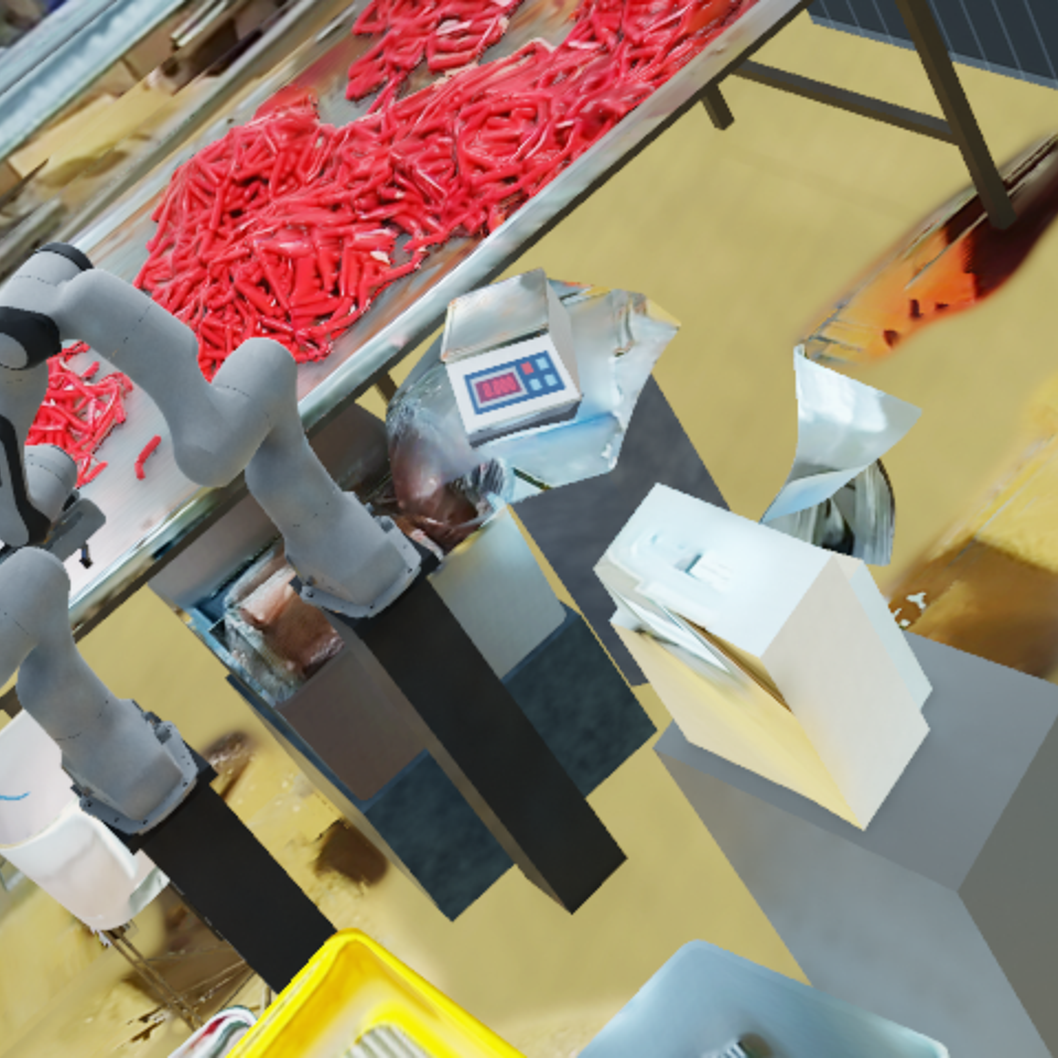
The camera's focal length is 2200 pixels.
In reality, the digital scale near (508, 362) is 0.22m wide.
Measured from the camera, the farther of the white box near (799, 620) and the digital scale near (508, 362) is the digital scale.
